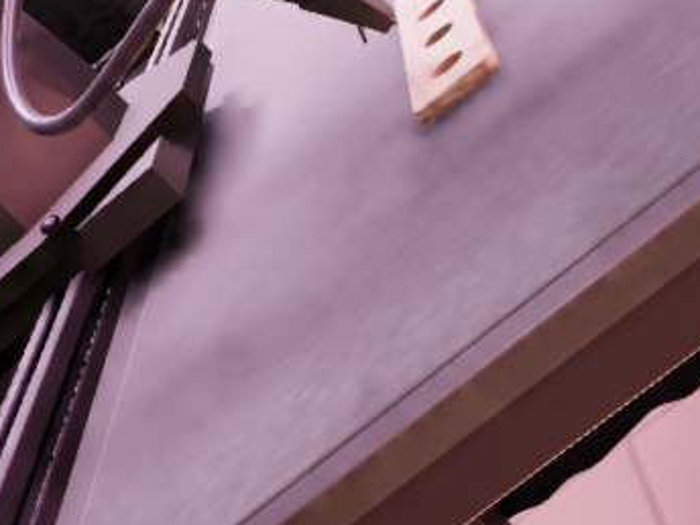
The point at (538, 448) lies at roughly 288 mm from the camera.
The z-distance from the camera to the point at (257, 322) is 395 mm.
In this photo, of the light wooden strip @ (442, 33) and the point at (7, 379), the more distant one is the point at (7, 379).
